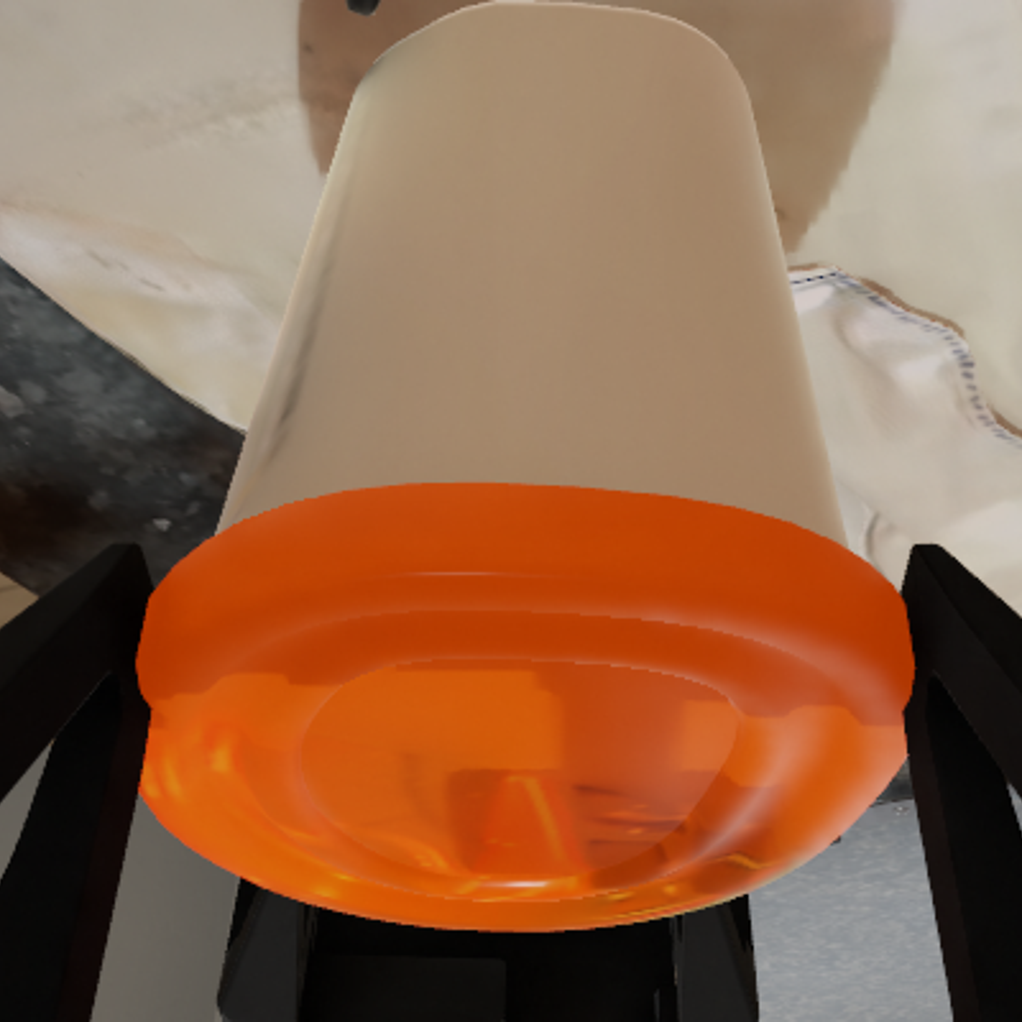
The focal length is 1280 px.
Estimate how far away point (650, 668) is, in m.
0.139
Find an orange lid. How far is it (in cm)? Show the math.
Location: (525, 693)
Edges: (151, 707), (903, 707)
Size in pixels = 903 - 151 = 752 px
Physical size ≈ 8.6 cm
Distance from the camera = focal length × physical size / size in pixels = 1280 × 8.6 / 752 = 14.6 cm
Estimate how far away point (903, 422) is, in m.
0.323
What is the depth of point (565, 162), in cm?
16.3
